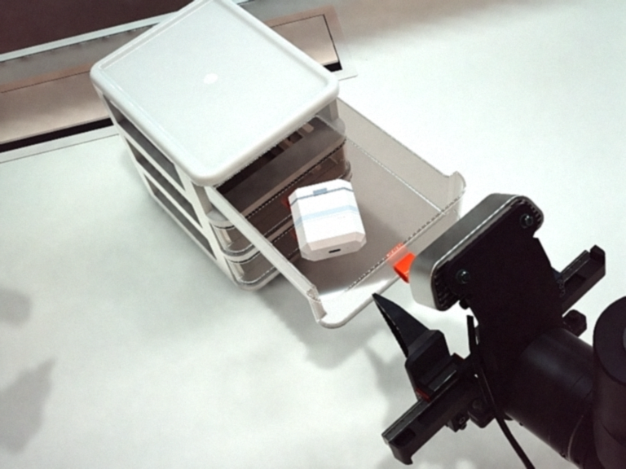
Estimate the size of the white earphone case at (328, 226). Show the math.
Real size ≈ 5.4 cm
Edges: (318, 184), (336, 256)
Size in pixels = √((336 - 318)² + (256 - 184)²) = 74 px
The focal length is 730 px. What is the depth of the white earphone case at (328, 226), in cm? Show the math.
Depth = focal length × real size / size in pixels = 730 × 5.4 / 74 = 53.3 cm
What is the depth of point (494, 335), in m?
0.361
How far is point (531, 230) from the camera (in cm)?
36.0
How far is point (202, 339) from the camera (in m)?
0.602
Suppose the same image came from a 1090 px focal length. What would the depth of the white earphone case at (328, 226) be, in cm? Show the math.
Depth = focal length × real size / size in pixels = 1090 × 5.4 / 74 = 79.5 cm
